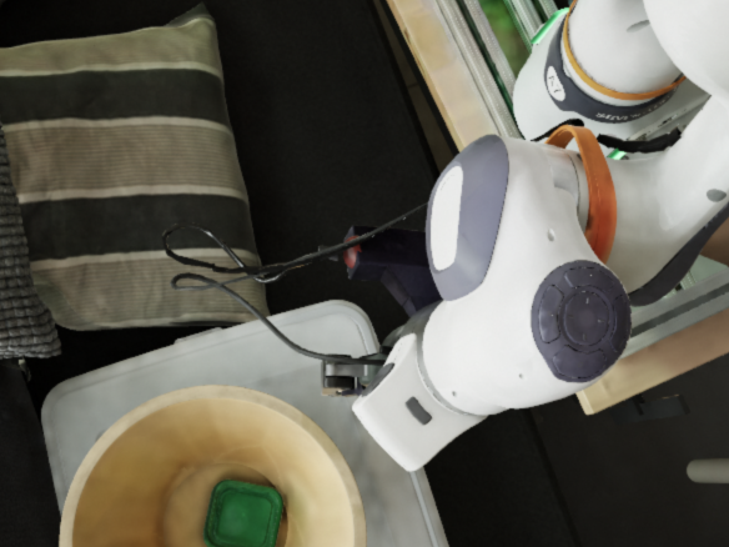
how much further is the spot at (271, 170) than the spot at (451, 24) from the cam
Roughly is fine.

0.29 meters

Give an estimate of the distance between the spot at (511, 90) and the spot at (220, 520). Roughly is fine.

0.58 meters

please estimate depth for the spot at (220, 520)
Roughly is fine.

1.14 meters

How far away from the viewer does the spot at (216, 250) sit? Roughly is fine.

1.23 meters

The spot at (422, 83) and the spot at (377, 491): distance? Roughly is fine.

0.48 meters

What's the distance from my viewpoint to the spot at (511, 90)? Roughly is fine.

1.08 meters

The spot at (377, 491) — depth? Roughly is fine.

1.16 meters

